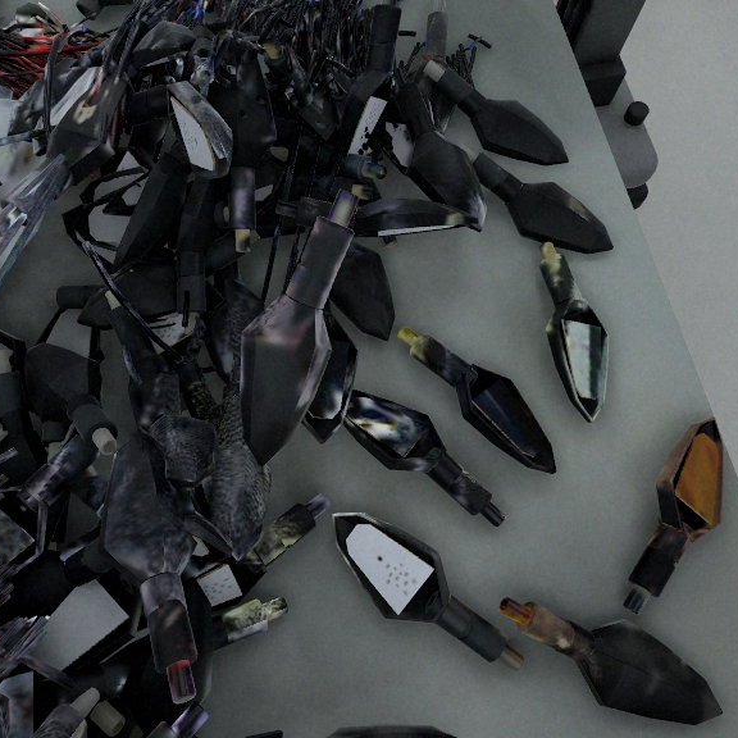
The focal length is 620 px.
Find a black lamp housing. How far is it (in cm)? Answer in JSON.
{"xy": [149, 55], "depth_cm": 35.4}
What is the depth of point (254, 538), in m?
0.323
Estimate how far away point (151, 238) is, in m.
0.365
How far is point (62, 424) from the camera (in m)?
0.362
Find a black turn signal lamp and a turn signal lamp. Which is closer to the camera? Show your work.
Black turn signal lamp: pixel (509, 133), depth ≈ 45.6 cm
Turn signal lamp: pixel (583, 374), depth ≈ 38.4 cm
Compare the depths: 38.4 < 45.6
Answer: turn signal lamp
